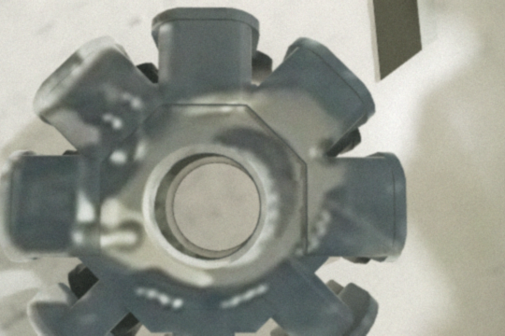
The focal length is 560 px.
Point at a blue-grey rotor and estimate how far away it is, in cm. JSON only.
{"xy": [212, 294], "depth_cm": 10.9}
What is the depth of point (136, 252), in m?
0.108
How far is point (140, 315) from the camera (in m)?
0.108
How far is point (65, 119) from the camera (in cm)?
10.8
